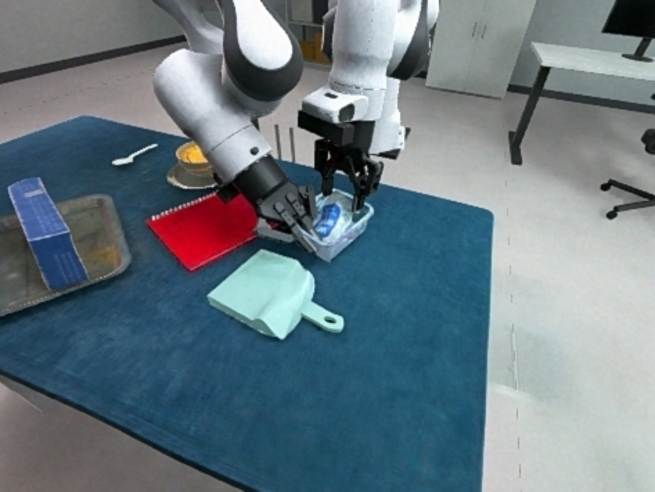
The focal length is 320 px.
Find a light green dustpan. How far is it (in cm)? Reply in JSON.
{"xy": [277, 283], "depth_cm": 49.5}
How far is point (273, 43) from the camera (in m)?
0.40
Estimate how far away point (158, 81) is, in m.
0.43
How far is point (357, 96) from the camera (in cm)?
46.0
